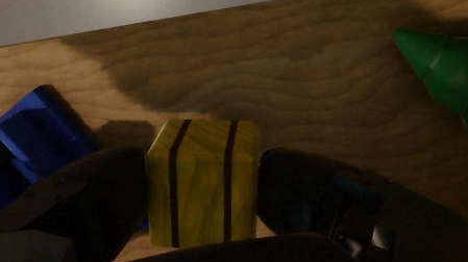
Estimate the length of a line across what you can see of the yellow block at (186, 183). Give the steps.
Real span ~ 2.8 cm
Edges: (147, 183), (257, 183)
Span in pixels = 257 - 147 = 110 px
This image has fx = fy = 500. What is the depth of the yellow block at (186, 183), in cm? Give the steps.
Depth = focal length * real span / span in pixels = 500 * 2.8 / 110 = 12.7 cm
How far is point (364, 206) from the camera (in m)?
0.101
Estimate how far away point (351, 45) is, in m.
0.172
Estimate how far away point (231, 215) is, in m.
0.131
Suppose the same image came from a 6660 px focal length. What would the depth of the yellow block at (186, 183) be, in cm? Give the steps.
Depth = focal length * real span / span in pixels = 6660 * 2.8 / 110 = 169.5 cm
